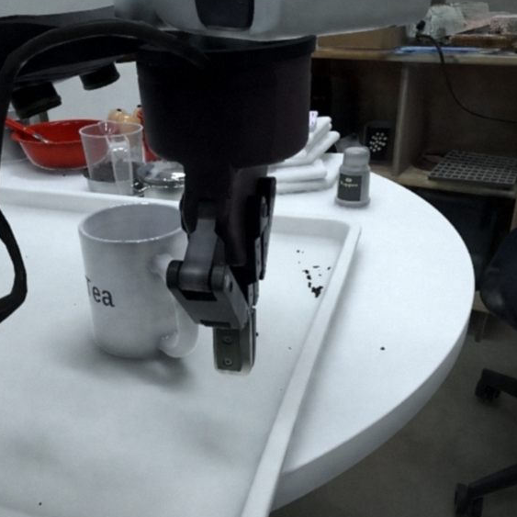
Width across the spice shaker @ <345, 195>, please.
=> Close to 0.039 meters.
